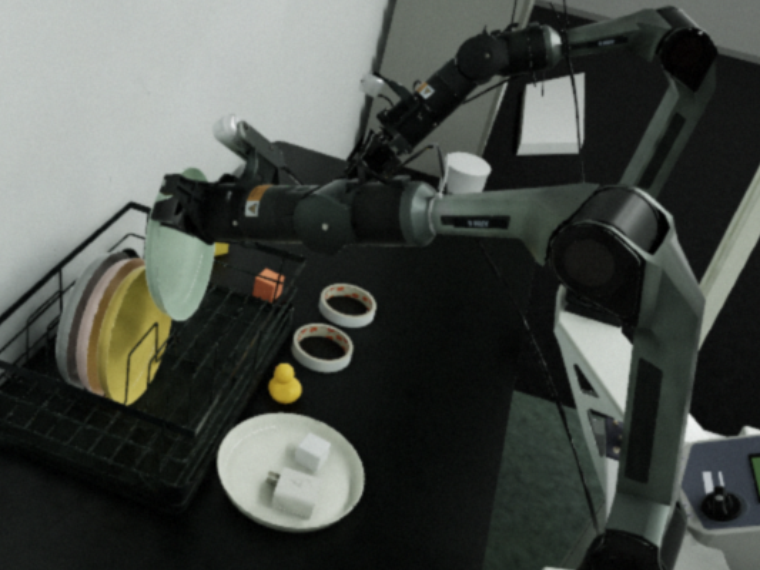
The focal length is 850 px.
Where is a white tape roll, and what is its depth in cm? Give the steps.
Position in the image: (355, 319)
Edge pixels: (319, 300), (374, 311)
Size in the image = sqrt((374 - 319)^2 + (311 - 300)^2) = 56 px
Real size ≈ 9.0 cm
Distance = focal length * real size / size in the image = 850 * 9.0 / 56 = 136.6 cm
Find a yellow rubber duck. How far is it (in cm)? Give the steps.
Position in the image: (288, 392)
Edge pixels: (285, 363), (285, 402)
Size in the image = 402 - 363 = 39 px
Real size ≈ 5.4 cm
Distance = focal length * real size / size in the image = 850 * 5.4 / 39 = 117.7 cm
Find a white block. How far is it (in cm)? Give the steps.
Position in the image: (304, 496)
Edge pixels: (284, 509), (297, 471)
Size in the image = sqrt((297 - 284)^2 + (509 - 471)^2) = 40 px
Real size ≈ 4.7 cm
Distance = focal length * real size / size in the image = 850 * 4.7 / 40 = 99.9 cm
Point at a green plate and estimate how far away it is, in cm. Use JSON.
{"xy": [184, 278], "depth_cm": 105.6}
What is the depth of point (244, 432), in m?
1.10
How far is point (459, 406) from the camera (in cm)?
123.0
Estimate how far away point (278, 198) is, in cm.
80.6
